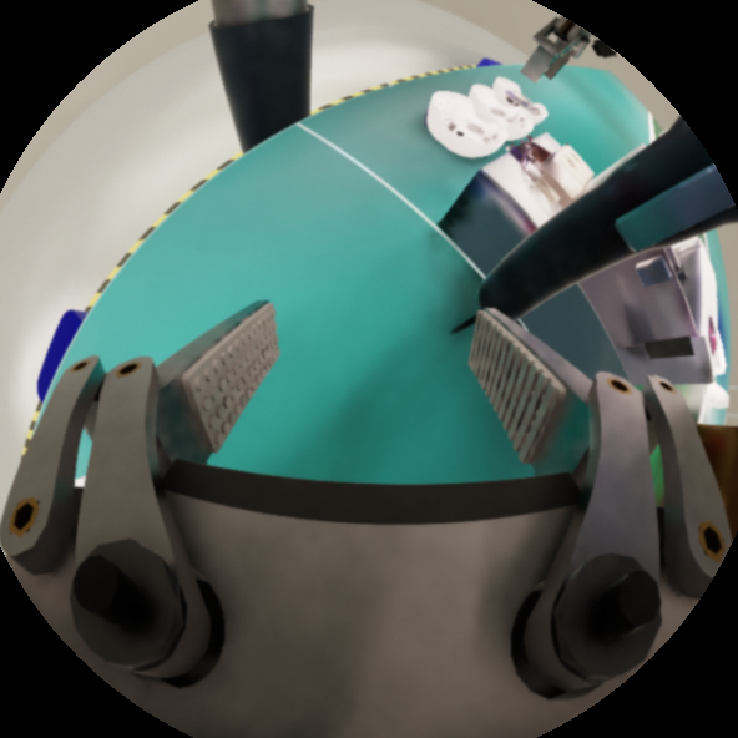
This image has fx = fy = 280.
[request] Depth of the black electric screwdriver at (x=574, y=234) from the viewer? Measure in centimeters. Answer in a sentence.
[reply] From where the picture was taken, the black electric screwdriver at (x=574, y=234) is about 8.4 centimeters away.
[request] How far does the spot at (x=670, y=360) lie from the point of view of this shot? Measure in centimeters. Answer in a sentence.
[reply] The spot at (x=670, y=360) lies at roughly 9.9 centimeters from the camera.
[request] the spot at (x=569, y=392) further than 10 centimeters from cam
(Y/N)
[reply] N
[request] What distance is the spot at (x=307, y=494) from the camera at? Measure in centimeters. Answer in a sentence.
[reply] The spot at (x=307, y=494) sits 2.6 centimeters from the camera.
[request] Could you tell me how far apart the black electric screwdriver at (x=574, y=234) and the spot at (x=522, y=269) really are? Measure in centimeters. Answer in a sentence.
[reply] The real-world distance between the black electric screwdriver at (x=574, y=234) and the spot at (x=522, y=269) is approximately 3.4 centimeters.
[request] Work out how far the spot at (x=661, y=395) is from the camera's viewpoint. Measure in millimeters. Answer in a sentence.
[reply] Looking through the camera, the spot at (x=661, y=395) is about 34 millimeters away.
